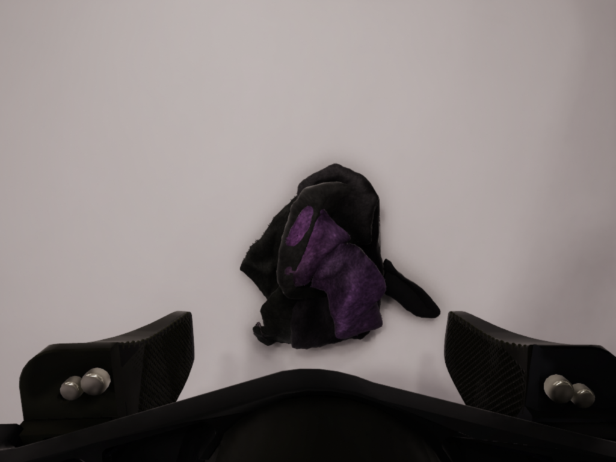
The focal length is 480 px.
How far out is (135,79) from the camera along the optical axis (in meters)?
0.248

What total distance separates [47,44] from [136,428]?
0.733 ft

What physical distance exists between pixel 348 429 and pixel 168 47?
8.63 inches

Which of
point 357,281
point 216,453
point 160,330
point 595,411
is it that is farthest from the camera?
point 357,281

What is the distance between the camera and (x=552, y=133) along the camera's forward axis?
0.250 m

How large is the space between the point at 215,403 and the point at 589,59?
25.2cm

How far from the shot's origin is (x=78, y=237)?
0.852 ft

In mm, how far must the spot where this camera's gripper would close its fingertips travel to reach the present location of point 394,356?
91

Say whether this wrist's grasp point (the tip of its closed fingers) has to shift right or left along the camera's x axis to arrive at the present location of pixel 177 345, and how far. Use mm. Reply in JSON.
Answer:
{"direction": "left", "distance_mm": 51}

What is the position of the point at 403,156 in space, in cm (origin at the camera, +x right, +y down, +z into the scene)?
(5.1, -3.9, 25.2)

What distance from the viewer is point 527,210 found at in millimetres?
256

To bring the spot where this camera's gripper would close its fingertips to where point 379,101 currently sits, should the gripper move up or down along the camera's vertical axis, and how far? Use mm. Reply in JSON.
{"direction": "up", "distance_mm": 110}

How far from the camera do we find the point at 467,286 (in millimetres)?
262

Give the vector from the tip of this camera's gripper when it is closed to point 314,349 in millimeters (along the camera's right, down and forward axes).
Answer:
(-1, 24, 75)

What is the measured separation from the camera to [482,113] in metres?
0.249

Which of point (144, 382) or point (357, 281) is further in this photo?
point (357, 281)

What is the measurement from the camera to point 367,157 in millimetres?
253

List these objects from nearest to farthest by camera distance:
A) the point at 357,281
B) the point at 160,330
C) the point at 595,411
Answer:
the point at 595,411
the point at 160,330
the point at 357,281

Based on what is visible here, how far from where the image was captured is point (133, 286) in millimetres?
263

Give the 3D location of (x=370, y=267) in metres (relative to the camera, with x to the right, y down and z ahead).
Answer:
(0.029, 0.017, 0.222)

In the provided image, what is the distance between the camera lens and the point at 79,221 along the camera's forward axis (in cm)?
25.8

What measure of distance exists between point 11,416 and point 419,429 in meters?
0.269

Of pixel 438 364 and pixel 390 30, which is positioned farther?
pixel 438 364

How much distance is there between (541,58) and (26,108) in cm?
26.8

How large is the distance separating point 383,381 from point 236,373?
83 millimetres

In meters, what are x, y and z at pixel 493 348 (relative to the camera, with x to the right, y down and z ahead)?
(0.056, 0.036, 0.145)

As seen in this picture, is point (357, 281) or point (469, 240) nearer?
point (357, 281)
